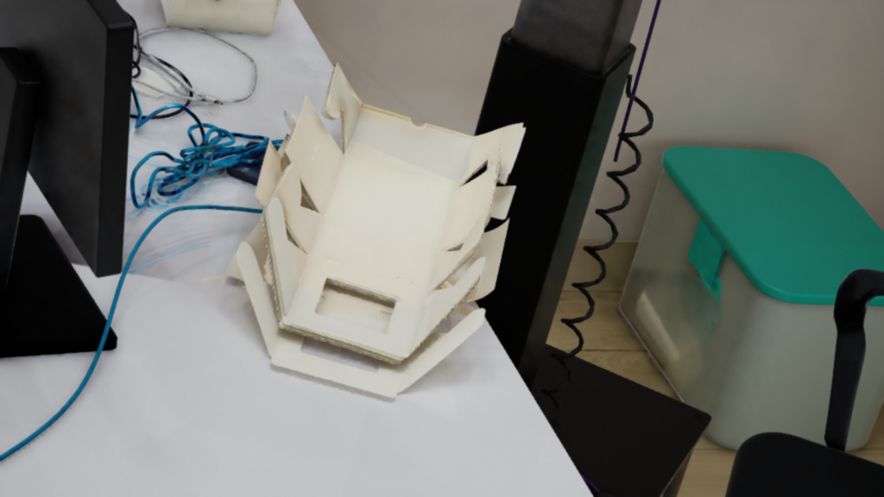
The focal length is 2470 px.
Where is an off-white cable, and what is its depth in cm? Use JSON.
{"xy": [213, 98], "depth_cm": 274.7}
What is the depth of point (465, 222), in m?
2.582
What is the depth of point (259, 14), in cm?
293.2
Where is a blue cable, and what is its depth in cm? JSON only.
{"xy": [173, 160], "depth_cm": 256.7}
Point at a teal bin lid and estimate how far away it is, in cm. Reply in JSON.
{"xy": [769, 215], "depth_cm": 411.7}
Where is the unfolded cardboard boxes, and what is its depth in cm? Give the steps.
Location: (375, 196)
Edge pixels: (278, 187), (476, 244)
Apparent span = √((476 − 278)² + (244 − 187)²) = 206 px
Real span ≈ 20.8 cm
Distance from the camera = focal length × real span / apparent span = 2470 × 20.8 / 206 = 249.4 cm
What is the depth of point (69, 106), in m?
2.131
